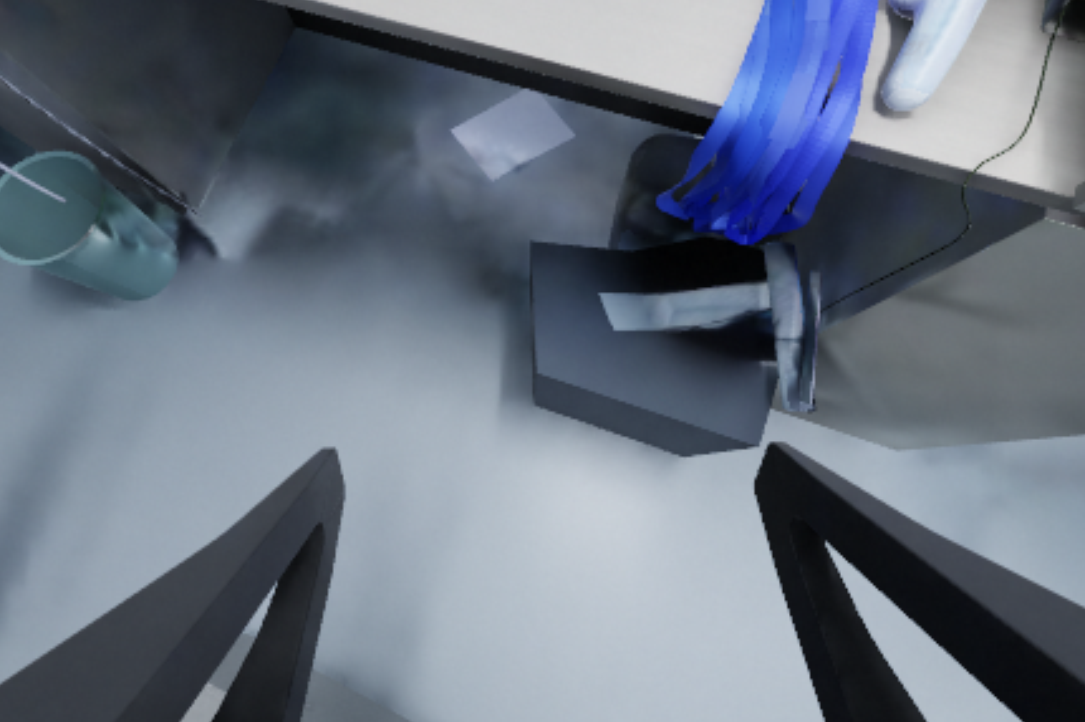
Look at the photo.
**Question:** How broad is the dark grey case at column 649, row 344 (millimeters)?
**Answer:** 348

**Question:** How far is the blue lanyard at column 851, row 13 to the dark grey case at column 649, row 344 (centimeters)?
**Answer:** 43.6

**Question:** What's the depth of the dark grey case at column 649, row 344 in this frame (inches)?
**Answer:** 29.7

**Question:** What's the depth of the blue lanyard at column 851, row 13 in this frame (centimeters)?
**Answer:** 39.8

